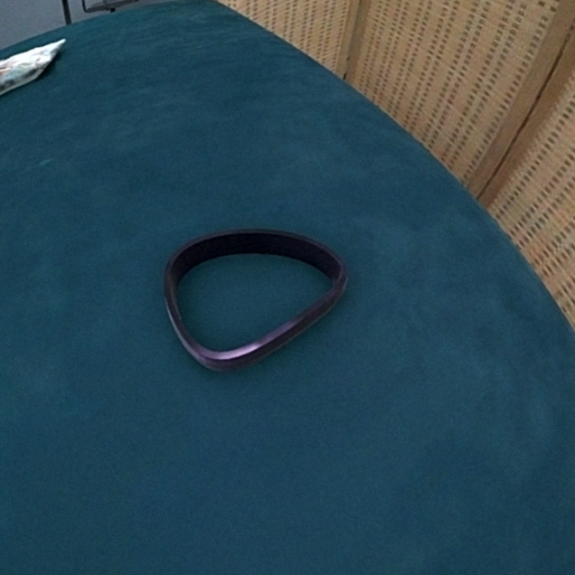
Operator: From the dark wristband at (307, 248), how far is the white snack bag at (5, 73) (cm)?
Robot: 38.0 cm
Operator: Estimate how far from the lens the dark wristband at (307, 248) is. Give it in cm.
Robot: 11.1 cm
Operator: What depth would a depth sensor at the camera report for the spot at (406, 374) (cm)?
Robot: 9.9 cm
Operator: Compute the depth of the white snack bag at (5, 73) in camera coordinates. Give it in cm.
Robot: 19.2 cm
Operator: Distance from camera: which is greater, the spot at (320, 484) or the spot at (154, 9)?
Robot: the spot at (154, 9)
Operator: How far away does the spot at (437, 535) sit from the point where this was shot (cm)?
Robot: 7.0 cm
